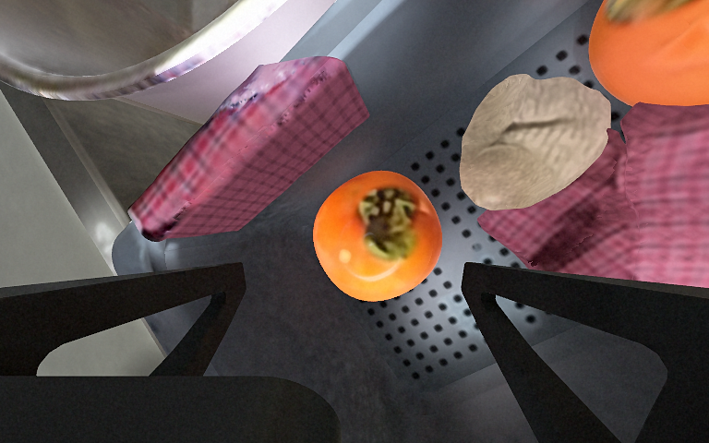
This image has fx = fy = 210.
| the orange persimmon at (390, 249) forward offset from the fingertips along the gripper's pointing direction (millimetres) | 21 |
| Up/down (gripper camera) from the tool axis to the spot at (621, 371) | down |
| wrist cam up-down from the tool axis to the orange persimmon at (390, 249) (millimetres) | 4 up |
| depth reading for the spot at (98, 156) (millimetres) | 122 |
| gap fingertips the spot at (636, 197) (millimetres) | 160 |
| the orange persimmon at (390, 249) horizontal offset from tool tip (millimetres) | 20 to the right |
| L/R of the spot at (98, 156) w.r.t. gripper | left |
| gripper line to the spot at (98, 156), vertical (wrist cam) (millimetres) | 53 up |
